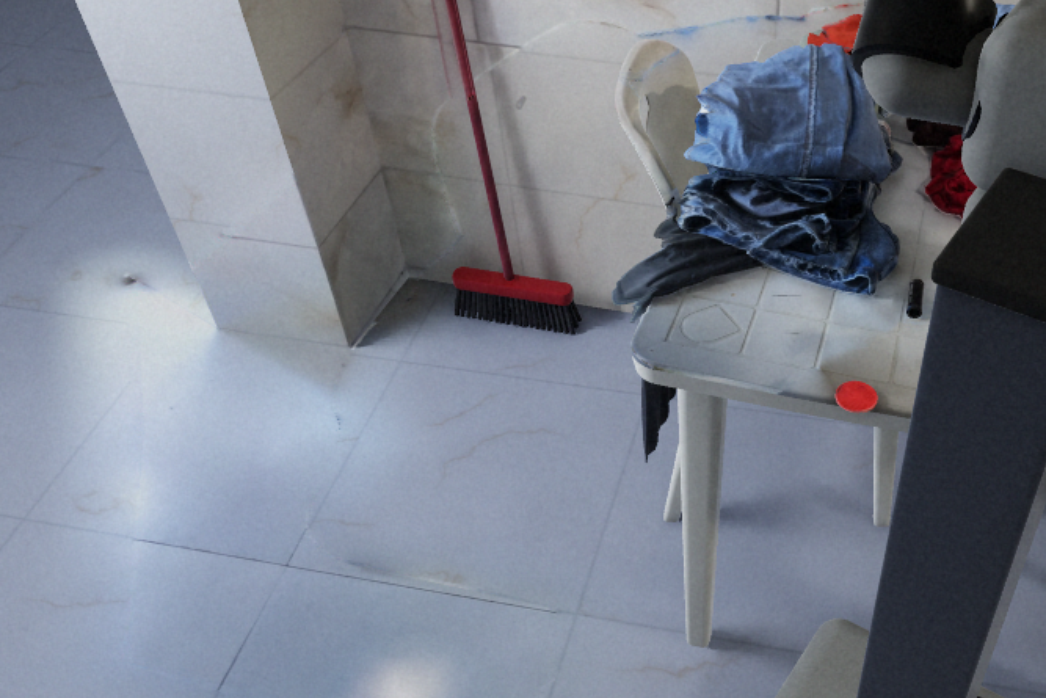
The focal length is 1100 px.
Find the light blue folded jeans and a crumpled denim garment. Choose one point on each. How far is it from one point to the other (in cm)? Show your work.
Light blue folded jeans: at (783, 119), depth ≈ 149.5 cm
Crumpled denim garment: at (825, 245), depth ≈ 145.2 cm
Offset in the image plane ≈ 18.5 cm
Depth offset = 149.5 − 145.2 = 4.3 cm
Distance = √(offset in the image plane² + depth offset²) = √(18.5² + 4.3²) = 19.0 cm
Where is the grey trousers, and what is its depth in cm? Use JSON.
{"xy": [676, 259], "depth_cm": 146.7}
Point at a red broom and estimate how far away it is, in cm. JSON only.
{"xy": [504, 286], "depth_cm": 241.9}
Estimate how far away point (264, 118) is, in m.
2.029
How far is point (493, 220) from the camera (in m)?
2.325
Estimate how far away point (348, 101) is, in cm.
222.3
